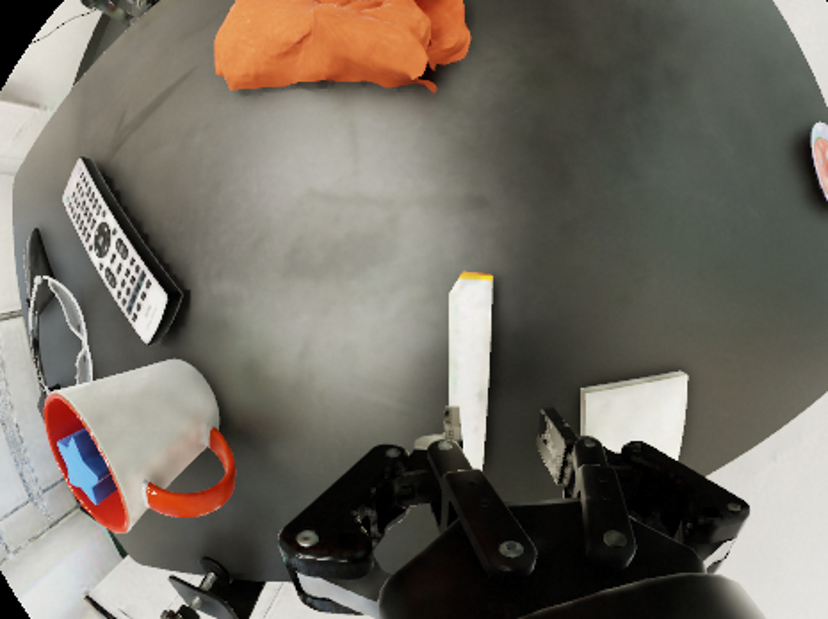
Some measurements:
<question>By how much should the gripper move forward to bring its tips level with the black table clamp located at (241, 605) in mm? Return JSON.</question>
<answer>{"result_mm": 31}</answer>
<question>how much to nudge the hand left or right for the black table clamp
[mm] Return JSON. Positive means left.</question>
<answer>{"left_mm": 251}</answer>
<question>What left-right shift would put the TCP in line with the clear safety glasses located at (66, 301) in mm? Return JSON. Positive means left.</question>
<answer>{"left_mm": 402}</answer>
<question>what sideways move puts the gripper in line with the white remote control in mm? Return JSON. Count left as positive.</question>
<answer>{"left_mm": 255}</answer>
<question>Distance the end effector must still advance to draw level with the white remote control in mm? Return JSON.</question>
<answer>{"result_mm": 26}</answer>
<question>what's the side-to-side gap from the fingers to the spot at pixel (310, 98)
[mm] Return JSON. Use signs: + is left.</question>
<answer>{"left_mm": 111}</answer>
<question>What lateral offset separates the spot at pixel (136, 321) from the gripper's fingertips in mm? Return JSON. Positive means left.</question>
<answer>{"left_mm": 251}</answer>
